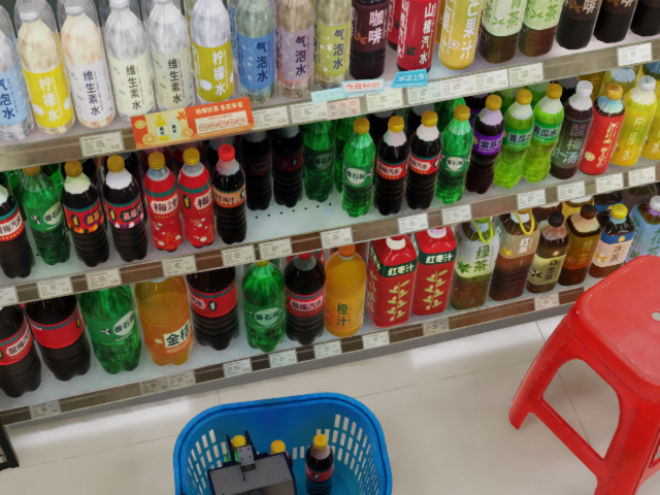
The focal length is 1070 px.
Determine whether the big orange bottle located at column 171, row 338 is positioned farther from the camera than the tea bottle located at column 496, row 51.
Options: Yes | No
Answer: Yes
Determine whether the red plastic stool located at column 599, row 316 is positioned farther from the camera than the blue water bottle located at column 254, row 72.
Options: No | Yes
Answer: Yes
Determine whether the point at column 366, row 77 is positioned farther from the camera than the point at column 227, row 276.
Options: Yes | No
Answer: No
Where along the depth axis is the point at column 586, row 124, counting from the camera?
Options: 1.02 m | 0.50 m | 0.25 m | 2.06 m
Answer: 2.06 m
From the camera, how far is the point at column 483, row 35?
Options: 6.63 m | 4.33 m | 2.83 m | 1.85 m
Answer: 1.85 m
